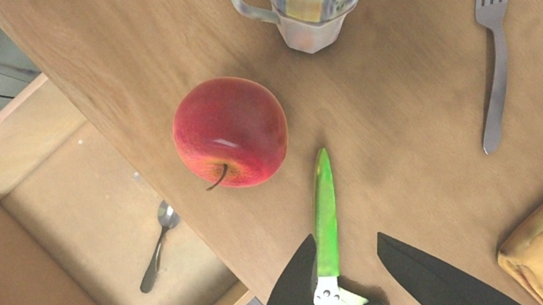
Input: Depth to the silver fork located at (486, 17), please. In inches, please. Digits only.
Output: 6.8
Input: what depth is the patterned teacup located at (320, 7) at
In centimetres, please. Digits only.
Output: 13.4
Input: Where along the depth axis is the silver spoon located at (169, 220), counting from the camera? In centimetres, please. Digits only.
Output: 41.2
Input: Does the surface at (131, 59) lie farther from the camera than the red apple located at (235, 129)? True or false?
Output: True
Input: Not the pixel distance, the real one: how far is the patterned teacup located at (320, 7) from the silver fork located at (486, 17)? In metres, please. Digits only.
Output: 0.182
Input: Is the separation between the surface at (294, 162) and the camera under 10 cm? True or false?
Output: False
